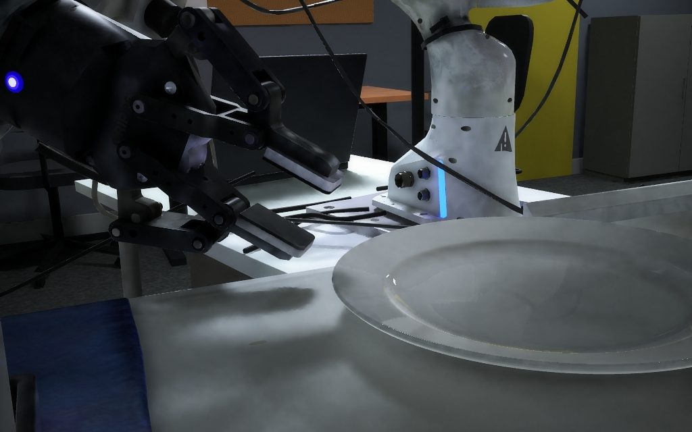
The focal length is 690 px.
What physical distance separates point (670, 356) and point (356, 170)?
1211mm

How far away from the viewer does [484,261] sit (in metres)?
0.365

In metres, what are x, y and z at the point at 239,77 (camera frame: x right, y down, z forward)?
(-0.050, -0.065, 0.325)

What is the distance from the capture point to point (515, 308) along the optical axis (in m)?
0.302

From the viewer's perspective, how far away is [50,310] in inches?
12.49

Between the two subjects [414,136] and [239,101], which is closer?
[239,101]

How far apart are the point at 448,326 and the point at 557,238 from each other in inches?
4.88

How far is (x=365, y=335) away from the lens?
0.964ft

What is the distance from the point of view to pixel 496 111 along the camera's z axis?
89.2 cm

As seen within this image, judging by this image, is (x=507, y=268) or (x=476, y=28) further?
(x=476, y=28)

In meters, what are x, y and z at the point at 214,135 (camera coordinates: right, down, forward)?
(-0.064, -0.039, 0.337)

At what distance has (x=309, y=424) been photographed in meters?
0.227

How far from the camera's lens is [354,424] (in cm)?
22.7

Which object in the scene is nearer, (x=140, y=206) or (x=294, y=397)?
(x=294, y=397)

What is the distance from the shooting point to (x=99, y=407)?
0.231 meters

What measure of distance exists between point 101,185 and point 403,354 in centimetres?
114.0

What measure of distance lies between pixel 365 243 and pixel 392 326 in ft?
0.350
